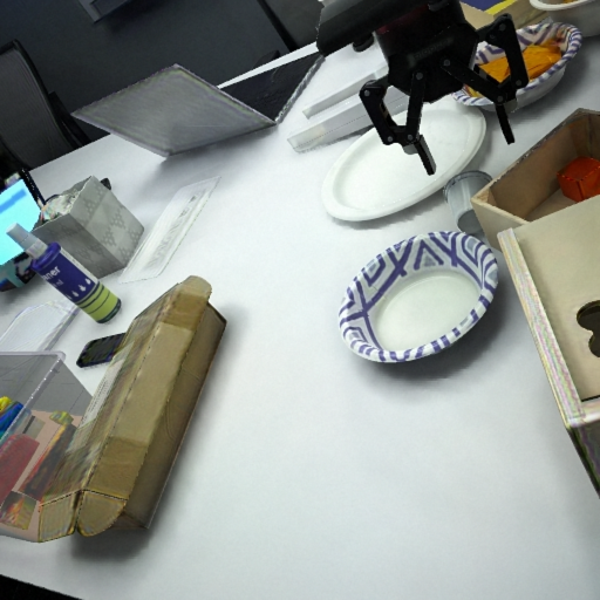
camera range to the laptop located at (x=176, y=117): 1046 mm
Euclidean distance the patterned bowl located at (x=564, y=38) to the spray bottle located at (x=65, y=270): 720 mm
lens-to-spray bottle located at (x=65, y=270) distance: 815 mm
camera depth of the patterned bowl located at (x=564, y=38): 658 mm
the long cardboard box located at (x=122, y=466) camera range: 514 mm
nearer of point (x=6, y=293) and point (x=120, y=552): point (x=120, y=552)
